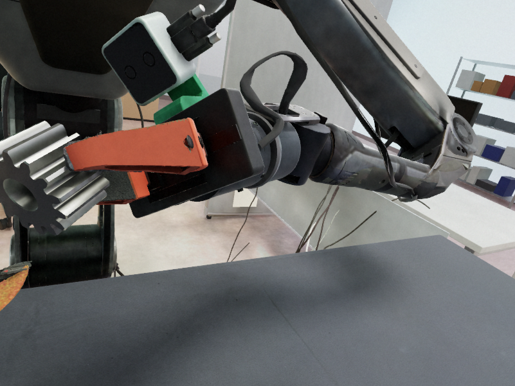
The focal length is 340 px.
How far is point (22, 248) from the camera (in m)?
0.628
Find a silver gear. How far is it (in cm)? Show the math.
Location: (31, 186)
Opposite edges: (14, 134), (71, 224)
Span in pixels = √((71 − 14)² + (224 − 134)²) = 107 px
True span ≈ 4.1 cm
Distance from the camera = focal length × true span / span in pixels = 340 × 4.1 / 107 = 13.0 cm
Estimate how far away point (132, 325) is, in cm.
38.9
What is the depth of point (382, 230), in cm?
131.1
